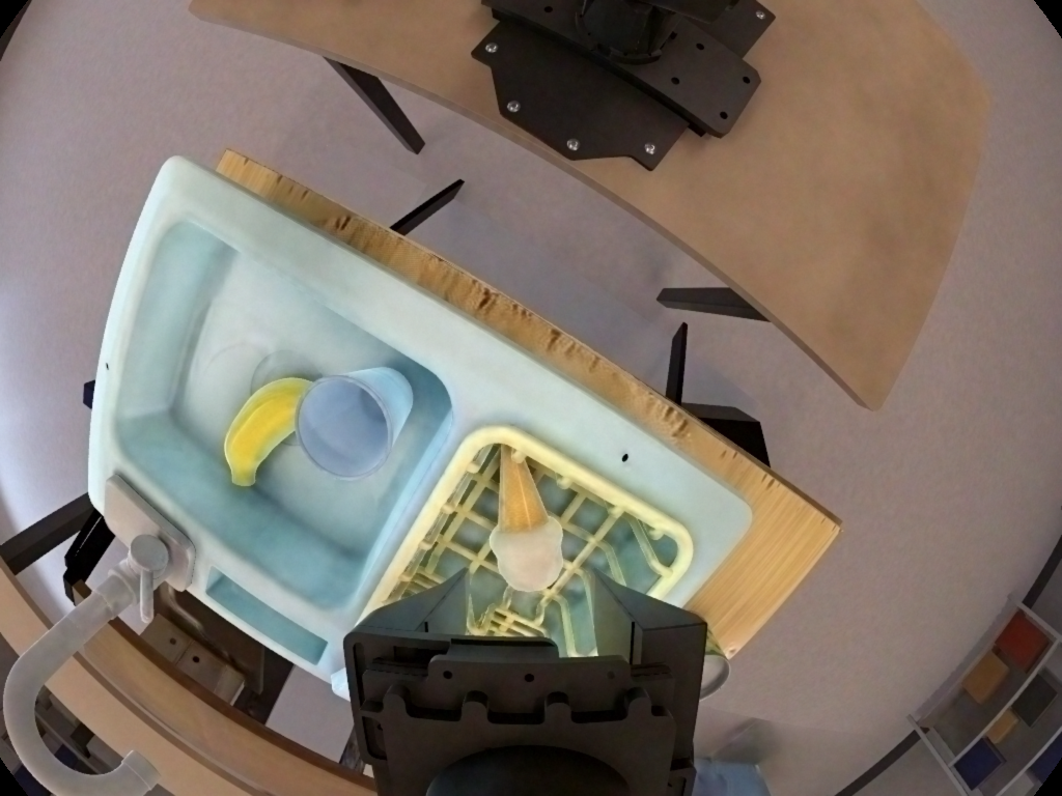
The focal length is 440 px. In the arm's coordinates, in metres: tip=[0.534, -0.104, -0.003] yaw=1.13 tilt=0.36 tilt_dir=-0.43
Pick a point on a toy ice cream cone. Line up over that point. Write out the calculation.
Toy ice cream cone: at (536, 532)
Where the gripper would land: (529, 540)
Gap right in the image ≈ 0.003 m
Gap up in the image ≈ 0.003 m
Image right, in the arm's axes = (cos(yaw), sin(yaw)) = (cos(1.13), sin(1.13)) = (0.427, 0.904)
Image up, in the arm's axes = (-sin(yaw), cos(yaw)) = (-0.904, 0.427)
Move = gap right · image right + gap up · image up = 0.003 · (0.427, 0.904) + 0.003 · (-0.904, 0.427) = (-0.001, 0.004) m
Goal = tip + move = (0.534, -0.104) + (-0.001, 0.004) = (0.533, -0.100) m
Length of the move = √((-0.001)² + 0.004²) = 0.004 m
Lined up to begin with (within 0.02 m)? 0.004 < 0.02, so yes
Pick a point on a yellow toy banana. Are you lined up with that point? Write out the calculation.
Yellow toy banana: at (262, 428)
Where the gripper would land: (529, 540)
Gap right in the image ≈ -0.160 m
Gap up in the image ≈ 0.053 m
Image right, in the arm's axes = (cos(yaw), sin(yaw)) = (cos(1.13), sin(1.13)) = (0.427, 0.904)
Image up, in the arm's axes = (-sin(yaw), cos(yaw)) = (-0.904, 0.427)
Move = gap right · image right + gap up · image up = -0.160 · (0.427, 0.904) + 0.053 · (-0.904, 0.427) = (-0.116, -0.122) m
Goal = tip + move = (0.534, -0.104) + (-0.116, -0.122) = (0.418, -0.226) m
Length of the move = √((-0.116)² + (-0.122)²) = 0.168 m
Lined up (within 0.02 m)? 0.168 ≥ 0.02, so no
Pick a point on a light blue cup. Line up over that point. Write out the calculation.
Light blue cup: at (358, 420)
Where the gripper would land: (529, 540)
Gap right in the image ≈ -0.099 m
Gap up in the image ≈ 0.055 m
Image right, in the arm's axes = (cos(yaw), sin(yaw)) = (cos(1.13), sin(1.13)) = (0.427, 0.904)
Image up, in the arm's axes = (-sin(yaw), cos(yaw)) = (-0.904, 0.427)
Move = gap right · image right + gap up · image up = -0.099 · (0.427, 0.904) + 0.055 · (-0.904, 0.427) = (-0.092, -0.066) m
Goal = tip + move = (0.534, -0.104) + (-0.092, -0.066) = (0.442, -0.170) m
Length of the move = √((-0.092)² + (-0.066)²) = 0.113 m
Lined up to begin with (within 0.02 m)? 0.113 ≥ 0.02, so no
